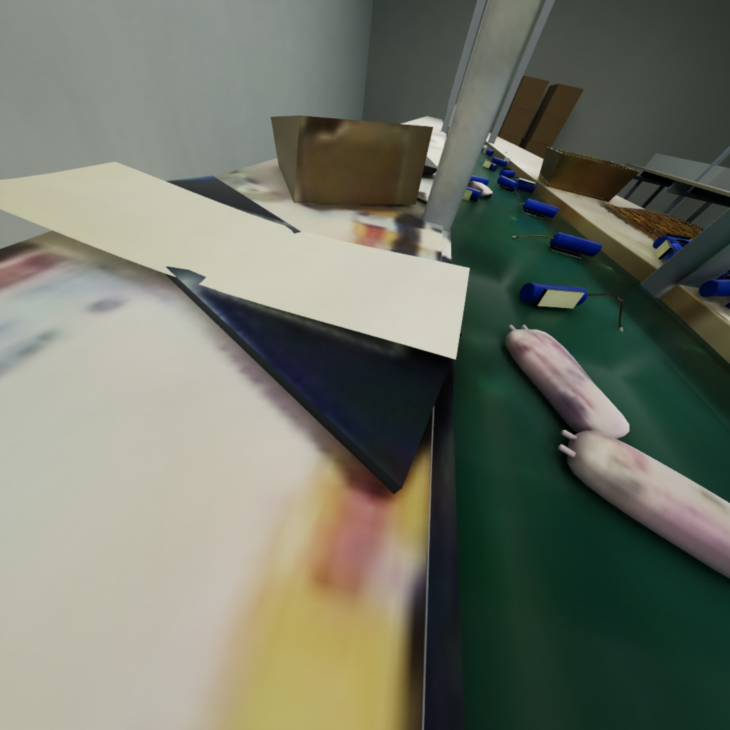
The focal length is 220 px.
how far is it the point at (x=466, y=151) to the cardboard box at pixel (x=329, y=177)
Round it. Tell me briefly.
6 inches
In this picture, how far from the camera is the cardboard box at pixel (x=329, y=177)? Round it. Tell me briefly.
About 10 inches.
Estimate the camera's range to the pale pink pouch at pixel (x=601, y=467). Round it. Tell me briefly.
The depth is 4 inches.
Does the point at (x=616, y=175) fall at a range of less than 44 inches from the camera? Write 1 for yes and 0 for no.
1
